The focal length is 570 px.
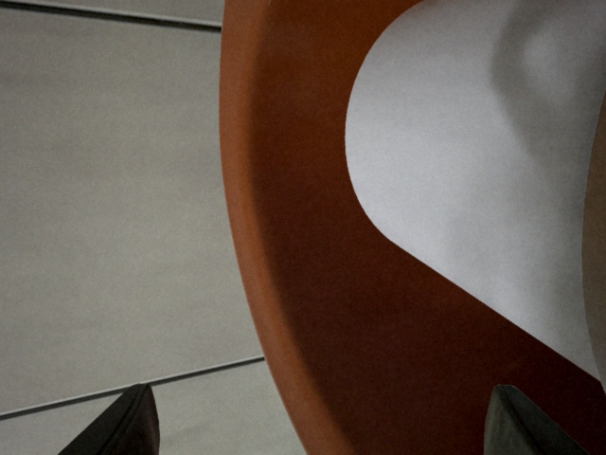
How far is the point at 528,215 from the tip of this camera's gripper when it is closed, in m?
0.082

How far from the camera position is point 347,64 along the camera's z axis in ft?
1.125

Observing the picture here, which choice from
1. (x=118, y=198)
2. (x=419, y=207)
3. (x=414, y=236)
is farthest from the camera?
(x=118, y=198)

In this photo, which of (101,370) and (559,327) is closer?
(559,327)

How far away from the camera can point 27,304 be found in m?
0.449

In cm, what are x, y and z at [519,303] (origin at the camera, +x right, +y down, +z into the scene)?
(6.7, 2.4, 17.5)

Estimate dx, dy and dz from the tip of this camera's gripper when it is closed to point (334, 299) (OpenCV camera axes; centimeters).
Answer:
(1.5, 0.6, 21.6)

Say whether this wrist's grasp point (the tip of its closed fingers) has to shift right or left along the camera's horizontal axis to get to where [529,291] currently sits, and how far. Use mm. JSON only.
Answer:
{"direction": "right", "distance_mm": 63}

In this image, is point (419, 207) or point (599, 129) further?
point (419, 207)

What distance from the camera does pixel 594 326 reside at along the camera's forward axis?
0.124 meters

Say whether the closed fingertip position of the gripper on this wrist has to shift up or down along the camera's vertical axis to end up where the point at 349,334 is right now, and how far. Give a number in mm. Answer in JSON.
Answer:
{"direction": "down", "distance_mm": 23}

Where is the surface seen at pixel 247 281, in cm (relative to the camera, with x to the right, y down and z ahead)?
(-3.3, 3.2, 34.4)

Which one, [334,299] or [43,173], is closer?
[334,299]

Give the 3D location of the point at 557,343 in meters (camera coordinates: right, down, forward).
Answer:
(0.077, 0.035, 0.171)

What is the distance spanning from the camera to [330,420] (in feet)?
0.908

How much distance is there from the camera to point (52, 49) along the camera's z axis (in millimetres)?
403

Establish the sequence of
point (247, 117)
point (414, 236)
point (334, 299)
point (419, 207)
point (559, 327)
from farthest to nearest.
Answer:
1. point (247, 117)
2. point (334, 299)
3. point (414, 236)
4. point (419, 207)
5. point (559, 327)

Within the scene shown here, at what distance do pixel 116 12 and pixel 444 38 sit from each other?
0.299 m

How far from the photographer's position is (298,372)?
29.8 cm

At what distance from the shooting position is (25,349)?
0.458m

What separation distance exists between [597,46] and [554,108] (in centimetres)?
1.6

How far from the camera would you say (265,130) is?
34.9 cm

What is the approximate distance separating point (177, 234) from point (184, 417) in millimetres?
192

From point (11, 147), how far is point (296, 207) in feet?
0.714

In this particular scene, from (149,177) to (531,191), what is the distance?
0.372 m

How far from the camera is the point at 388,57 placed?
23.9cm

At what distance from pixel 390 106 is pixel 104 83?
0.280 m
